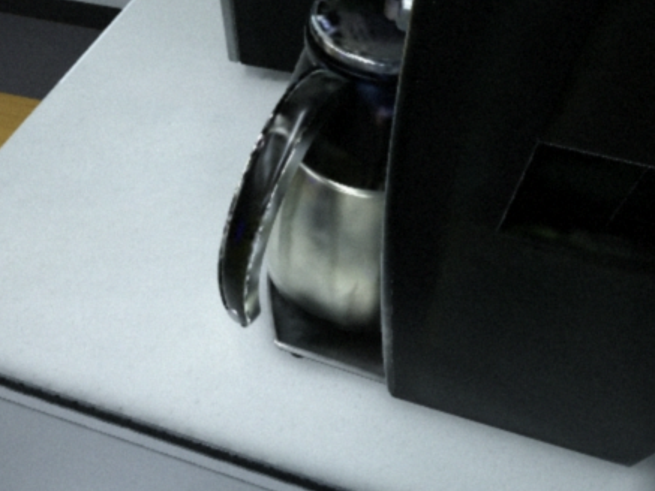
Give an estimate of the distance between the surface at (577, 24) and the surface at (237, 333).
[A] 7.9cm
[B] 19.6cm
[C] 12.4cm
[D] 30.9cm
D
Please report the distance between the lens and the surface at (216, 113).
[A] 183.4cm
[B] 98.9cm
[C] 28.8cm
[D] 53.3cm
D
camera to the surface at (444, 8) distance pls
[A] 8.4cm
[B] 4.8cm
[C] 14.7cm
C
Hey, which is nearer the camera, the surface at (237, 333) or the surface at (427, 57)?
[A] the surface at (427, 57)
[B] the surface at (237, 333)
A
What is the depth value of the surface at (57, 430)?
[A] 32.8cm
[B] 56.2cm
A
